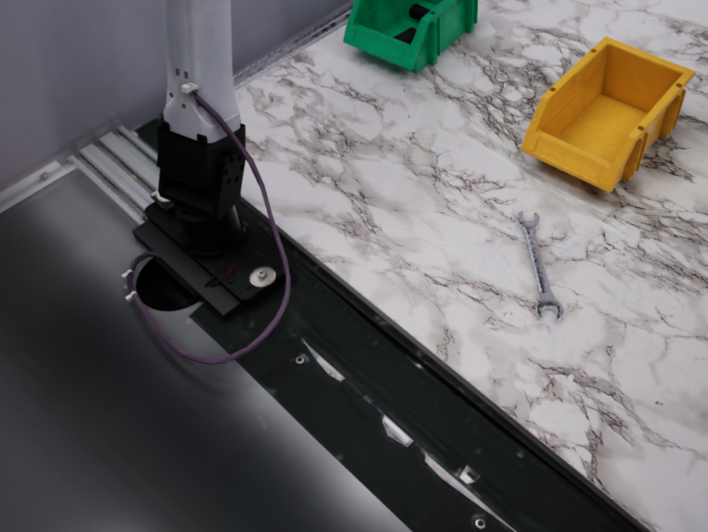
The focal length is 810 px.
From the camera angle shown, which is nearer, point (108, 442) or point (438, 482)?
point (438, 482)

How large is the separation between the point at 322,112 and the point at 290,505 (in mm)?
544

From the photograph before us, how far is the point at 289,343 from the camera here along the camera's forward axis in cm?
84.4

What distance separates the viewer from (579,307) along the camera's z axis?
83.8cm

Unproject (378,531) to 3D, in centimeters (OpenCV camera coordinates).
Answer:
(2.2, 23.1, 70.9)

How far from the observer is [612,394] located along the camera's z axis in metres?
0.771

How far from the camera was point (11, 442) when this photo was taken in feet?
2.638

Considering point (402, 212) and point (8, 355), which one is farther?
point (402, 212)

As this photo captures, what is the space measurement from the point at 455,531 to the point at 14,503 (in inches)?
16.09

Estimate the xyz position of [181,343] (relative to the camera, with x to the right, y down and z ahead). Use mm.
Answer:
(-182, 81, 859)

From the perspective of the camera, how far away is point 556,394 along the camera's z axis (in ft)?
2.550

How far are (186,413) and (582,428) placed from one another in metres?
0.382

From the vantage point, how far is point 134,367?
0.845m

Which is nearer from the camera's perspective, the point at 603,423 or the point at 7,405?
the point at 603,423

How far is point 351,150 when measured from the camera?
1026 millimetres

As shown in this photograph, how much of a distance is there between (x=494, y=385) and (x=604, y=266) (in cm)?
19.3

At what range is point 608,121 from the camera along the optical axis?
1008mm
